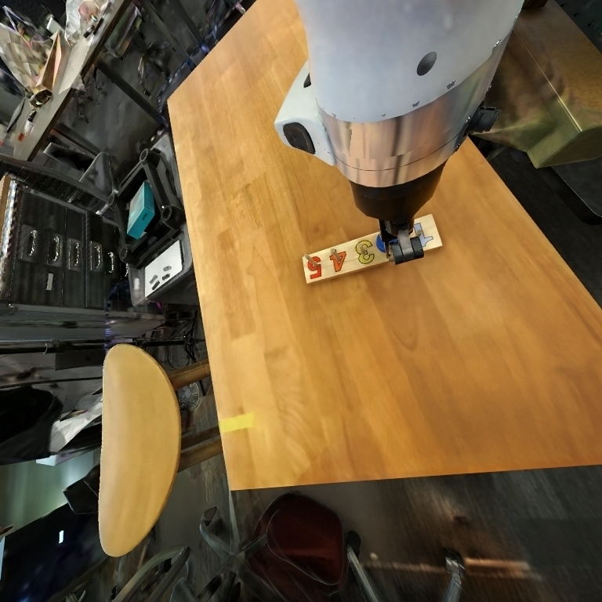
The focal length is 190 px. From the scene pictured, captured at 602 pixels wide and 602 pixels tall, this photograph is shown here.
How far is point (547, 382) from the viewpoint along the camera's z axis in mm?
227

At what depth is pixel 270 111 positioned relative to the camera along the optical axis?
1.564ft

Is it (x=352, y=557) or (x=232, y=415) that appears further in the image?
(x=352, y=557)

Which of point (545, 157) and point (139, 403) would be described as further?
point (139, 403)

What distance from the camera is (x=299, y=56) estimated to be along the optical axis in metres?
0.47

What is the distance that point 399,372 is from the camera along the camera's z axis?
28.8 cm

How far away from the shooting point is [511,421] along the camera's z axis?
0.767ft

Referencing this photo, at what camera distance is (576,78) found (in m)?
0.10

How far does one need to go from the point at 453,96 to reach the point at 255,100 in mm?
632

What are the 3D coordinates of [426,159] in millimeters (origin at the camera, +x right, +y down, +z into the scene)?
(71, -80, 110)

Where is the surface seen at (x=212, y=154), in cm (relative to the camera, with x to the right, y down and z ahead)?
(-25.1, -41.2, 54.7)

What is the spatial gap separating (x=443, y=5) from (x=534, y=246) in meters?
0.32

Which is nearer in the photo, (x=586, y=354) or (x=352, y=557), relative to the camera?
(x=586, y=354)

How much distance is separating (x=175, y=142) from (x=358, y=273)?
75.9 centimetres

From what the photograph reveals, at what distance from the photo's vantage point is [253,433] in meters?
0.37

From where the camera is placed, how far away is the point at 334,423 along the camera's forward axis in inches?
12.37

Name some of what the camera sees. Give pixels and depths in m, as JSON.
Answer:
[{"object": "office chair", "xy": [234, 556], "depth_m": 0.958}, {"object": "wooden peg board", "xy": [358, 261], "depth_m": 0.325}, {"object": "stool", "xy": [132, 408], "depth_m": 0.467}]

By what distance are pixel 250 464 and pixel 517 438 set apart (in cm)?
40.2
